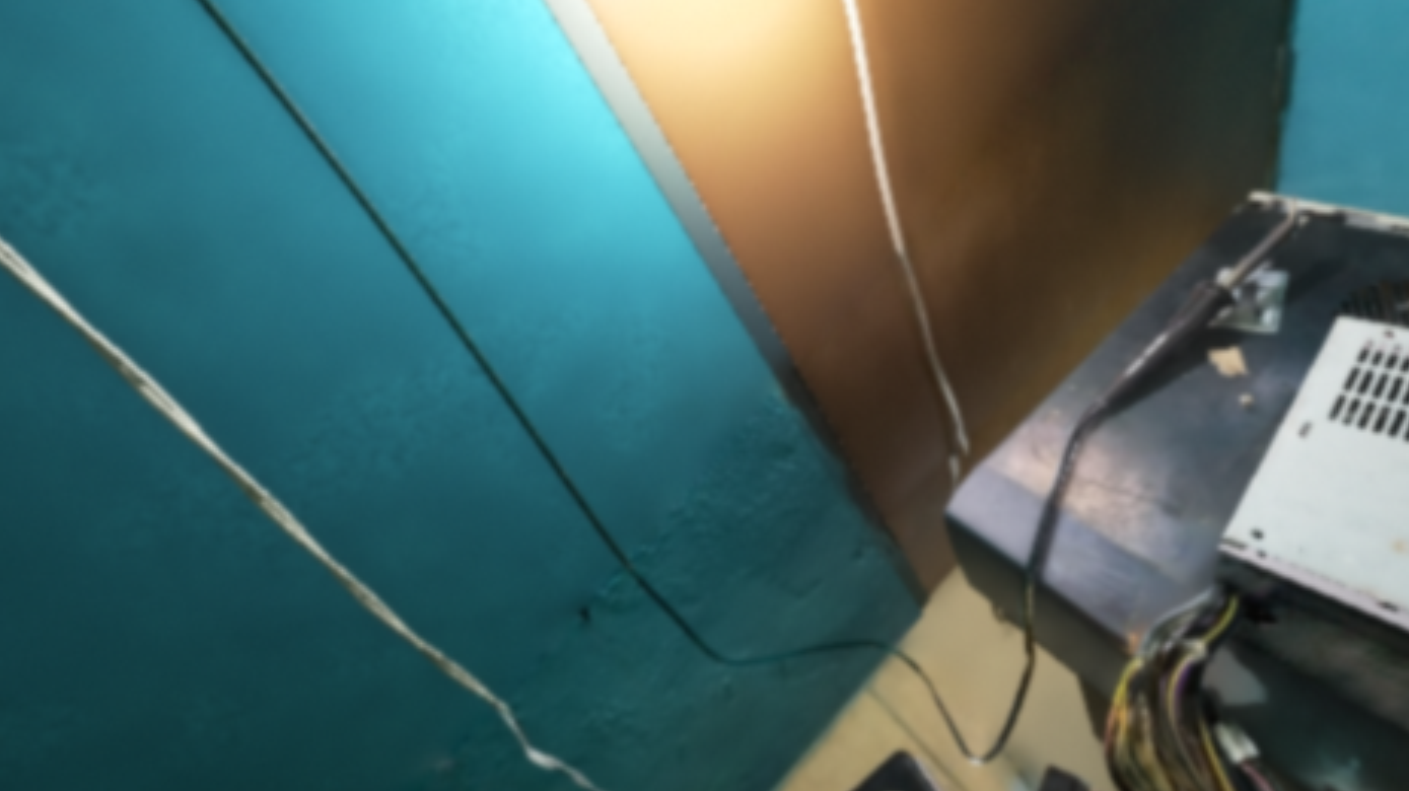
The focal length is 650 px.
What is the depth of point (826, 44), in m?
0.452
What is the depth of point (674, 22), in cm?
38.7
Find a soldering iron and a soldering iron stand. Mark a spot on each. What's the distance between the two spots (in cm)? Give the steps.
Soldering iron: at (1194, 314), depth ≈ 41.9 cm
Soldering iron stand: at (1270, 284), depth ≈ 44.4 cm
Offset across the image ≈ 7.2 cm
Depth offset = 44.4 − 41.9 = 2.5 cm
Total distance = √(offset across the image² + depth offset²) = √(7.2² + 2.5²) = 7.6 cm
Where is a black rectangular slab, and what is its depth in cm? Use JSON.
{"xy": [911, 780], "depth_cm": 67.0}
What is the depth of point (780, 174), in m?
0.470
